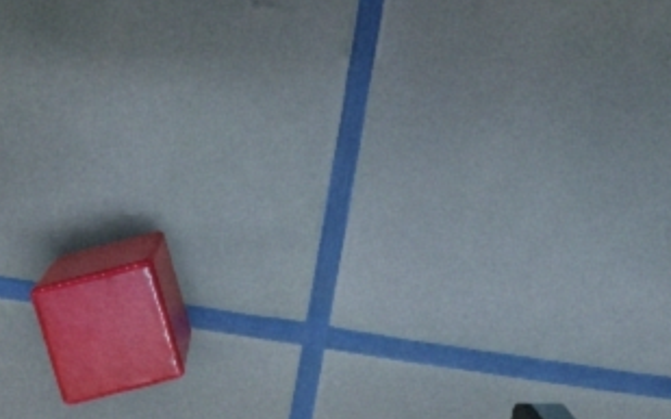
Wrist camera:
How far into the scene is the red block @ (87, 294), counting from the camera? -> ~0.337 metres
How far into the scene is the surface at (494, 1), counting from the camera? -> ~0.378 metres
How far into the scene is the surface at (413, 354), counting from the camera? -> ~0.408 metres
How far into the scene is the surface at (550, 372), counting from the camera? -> ~0.415 metres
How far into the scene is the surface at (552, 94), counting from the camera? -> ~0.389 metres
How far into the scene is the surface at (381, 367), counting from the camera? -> ~0.408 metres
